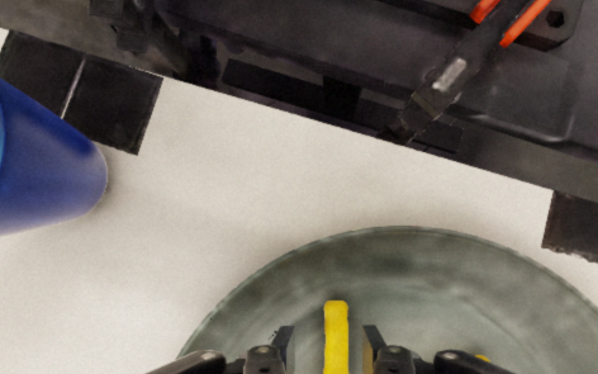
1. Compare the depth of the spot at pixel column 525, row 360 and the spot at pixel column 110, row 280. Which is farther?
The spot at pixel column 110, row 280.
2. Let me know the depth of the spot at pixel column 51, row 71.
226 mm.
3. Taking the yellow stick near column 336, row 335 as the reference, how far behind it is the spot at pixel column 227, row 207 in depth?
34 mm.
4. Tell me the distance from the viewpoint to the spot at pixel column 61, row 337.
205 mm.
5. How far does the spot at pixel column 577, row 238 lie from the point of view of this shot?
184 mm.
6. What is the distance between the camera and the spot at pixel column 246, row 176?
207 mm.
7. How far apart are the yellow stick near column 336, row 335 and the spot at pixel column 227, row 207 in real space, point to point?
94 mm.
